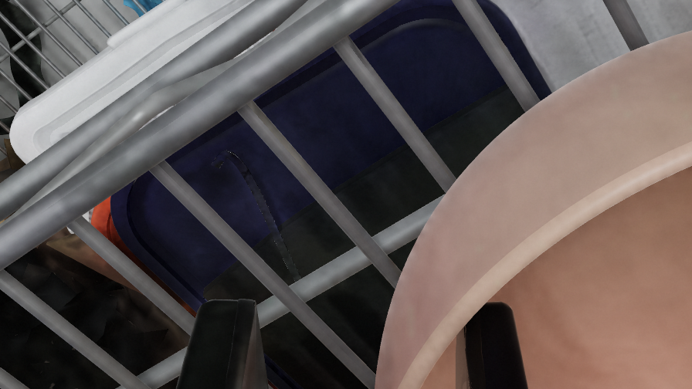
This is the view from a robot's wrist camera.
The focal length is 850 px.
1. How far should you strafe to line up with the spot at pixel (67, 193)?
About 51 millimeters to the left.
2. Is the fingertip distance to the spot at pixel (354, 226) shorter than 100 millimeters?
yes
3. How big is the sideways gap from the hand to the spot at pixel (611, 302), and which way?
Looks like 48 millimeters to the right.
4. In the direction the gripper is pointing, how far off is the spot at pixel (67, 193)?
Still 33 millimeters.
5. How much does the wrist need to advance for the fingertips to be even with the spot at pixel (611, 302)?
Estimated 40 millimeters.
